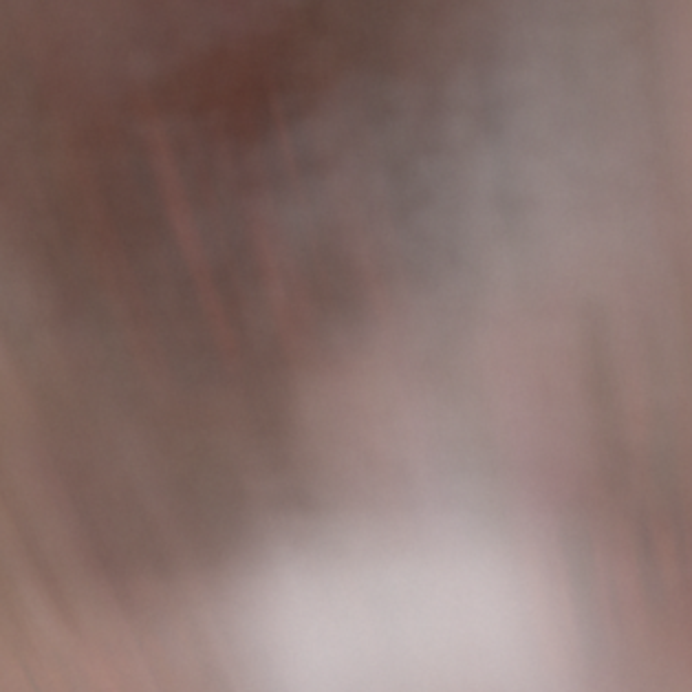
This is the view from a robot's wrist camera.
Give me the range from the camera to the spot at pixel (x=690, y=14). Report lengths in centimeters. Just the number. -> 11.5
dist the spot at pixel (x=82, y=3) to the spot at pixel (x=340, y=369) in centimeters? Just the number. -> 6.3
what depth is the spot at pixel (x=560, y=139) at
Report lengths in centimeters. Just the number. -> 12.1
